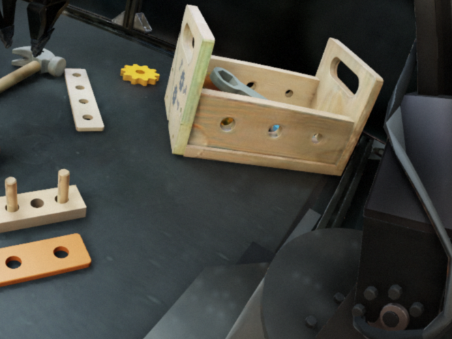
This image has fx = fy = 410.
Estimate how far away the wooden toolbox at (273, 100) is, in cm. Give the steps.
Actual span ≈ 23.0 cm
Opposite edges: (169, 76), (366, 122)
Apparent span = √((366 - 169)² + (122 - 76)²) = 202 px
Depth = focal length · actual span / apparent span = 410 · 23.0 / 202 = 46.7 cm
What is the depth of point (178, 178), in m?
0.396
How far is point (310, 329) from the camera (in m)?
0.151
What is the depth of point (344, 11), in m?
0.497
